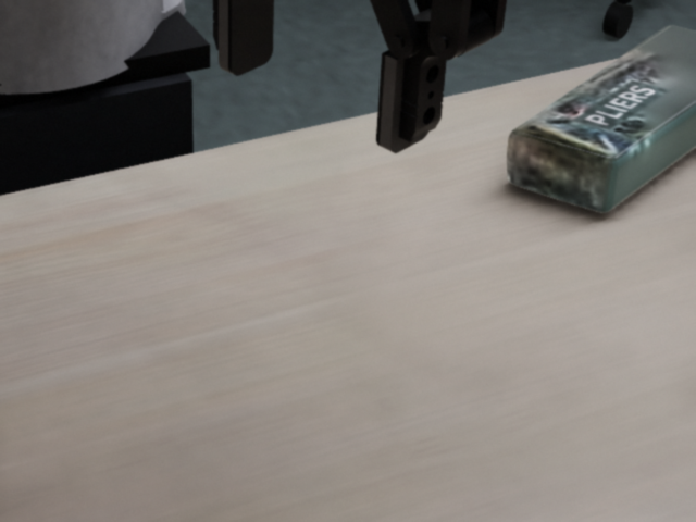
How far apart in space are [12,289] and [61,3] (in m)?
0.195

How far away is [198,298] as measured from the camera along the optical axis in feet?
2.480

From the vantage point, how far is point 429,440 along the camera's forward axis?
0.679m

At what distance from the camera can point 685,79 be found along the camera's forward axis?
34.62 inches

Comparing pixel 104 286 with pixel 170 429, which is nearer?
pixel 170 429

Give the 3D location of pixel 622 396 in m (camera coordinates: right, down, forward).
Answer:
(0.116, 0.057, 0.708)

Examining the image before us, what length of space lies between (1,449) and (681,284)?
320 mm

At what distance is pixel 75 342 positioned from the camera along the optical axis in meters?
0.726

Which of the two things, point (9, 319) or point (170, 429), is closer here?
point (170, 429)

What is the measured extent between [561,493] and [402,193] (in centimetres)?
22.8

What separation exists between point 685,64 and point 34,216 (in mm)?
353

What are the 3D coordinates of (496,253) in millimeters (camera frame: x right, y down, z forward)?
(70, -3, 795)

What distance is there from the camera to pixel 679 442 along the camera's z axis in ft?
2.244

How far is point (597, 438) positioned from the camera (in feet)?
2.244

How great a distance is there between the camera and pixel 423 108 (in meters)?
0.566

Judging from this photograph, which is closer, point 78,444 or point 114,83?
point 78,444

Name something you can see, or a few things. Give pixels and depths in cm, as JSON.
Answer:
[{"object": "rectangular box", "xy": [625, 144], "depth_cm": 82.1}]

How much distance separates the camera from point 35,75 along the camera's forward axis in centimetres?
89.1
